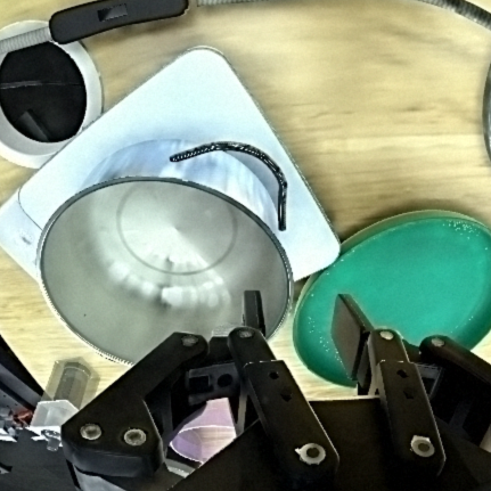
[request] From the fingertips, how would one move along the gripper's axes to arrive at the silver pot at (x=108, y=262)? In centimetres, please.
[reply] Looks like 10.5 centimeters to the left, 0.1 centimeters up and 6.0 centimeters forward.
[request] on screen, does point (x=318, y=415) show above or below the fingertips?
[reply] Point (x=318, y=415) appears below the fingertips in the photo.
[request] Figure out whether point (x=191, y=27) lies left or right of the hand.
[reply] Easy: left.
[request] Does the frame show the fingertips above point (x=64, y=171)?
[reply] No.
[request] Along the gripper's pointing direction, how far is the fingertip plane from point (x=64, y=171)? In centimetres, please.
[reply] Something like 4.4 centimeters.
